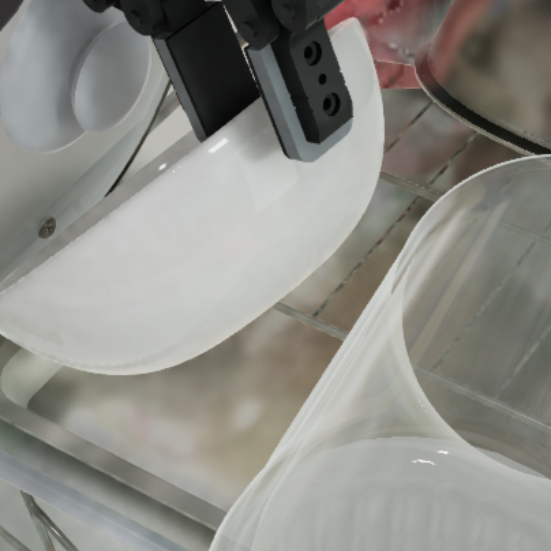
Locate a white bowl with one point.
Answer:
(119, 283)

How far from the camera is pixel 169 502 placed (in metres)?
0.602

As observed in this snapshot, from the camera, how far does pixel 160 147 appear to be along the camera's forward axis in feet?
2.531

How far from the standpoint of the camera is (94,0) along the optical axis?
1.708 ft

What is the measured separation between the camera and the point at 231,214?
52.5cm

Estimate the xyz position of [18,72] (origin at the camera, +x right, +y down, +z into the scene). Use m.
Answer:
(-0.079, -0.062, 0.562)

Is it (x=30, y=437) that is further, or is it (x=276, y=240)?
(x=30, y=437)

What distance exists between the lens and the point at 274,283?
0.548 metres

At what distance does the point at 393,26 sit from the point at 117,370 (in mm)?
169

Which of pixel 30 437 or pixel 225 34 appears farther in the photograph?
pixel 30 437

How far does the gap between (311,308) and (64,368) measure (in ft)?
0.308

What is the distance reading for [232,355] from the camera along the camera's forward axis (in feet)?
2.194

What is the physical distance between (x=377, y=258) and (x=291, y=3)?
25.3 cm

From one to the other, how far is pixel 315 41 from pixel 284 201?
0.204 feet

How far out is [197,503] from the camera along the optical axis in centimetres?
60.1

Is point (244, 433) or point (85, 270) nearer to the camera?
point (85, 270)

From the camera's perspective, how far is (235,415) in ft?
2.127

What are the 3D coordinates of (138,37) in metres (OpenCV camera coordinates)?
(-0.043, -0.075, 0.579)
